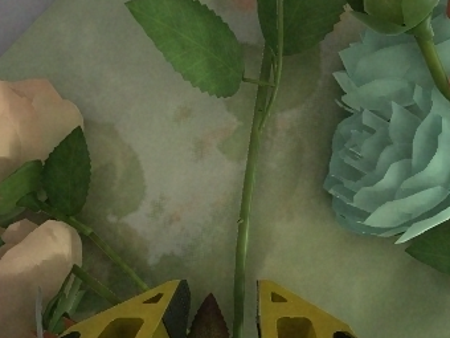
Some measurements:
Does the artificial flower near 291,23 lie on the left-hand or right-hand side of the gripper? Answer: right
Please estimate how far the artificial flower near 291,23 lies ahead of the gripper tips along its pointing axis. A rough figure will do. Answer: approx. 8 cm
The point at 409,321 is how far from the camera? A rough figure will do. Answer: approx. 14 cm
